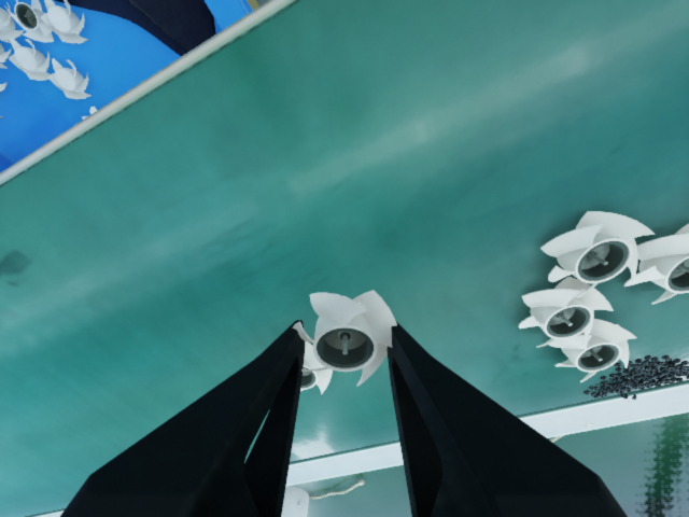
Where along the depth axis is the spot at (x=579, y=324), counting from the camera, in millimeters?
149 mm.

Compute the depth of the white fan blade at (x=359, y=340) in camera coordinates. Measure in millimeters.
111 mm.

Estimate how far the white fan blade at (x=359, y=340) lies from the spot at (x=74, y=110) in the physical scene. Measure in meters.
0.517 m.

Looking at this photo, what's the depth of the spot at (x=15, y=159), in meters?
0.397 m.

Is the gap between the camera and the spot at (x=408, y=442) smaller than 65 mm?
No.

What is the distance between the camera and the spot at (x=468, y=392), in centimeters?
6.0 cm.

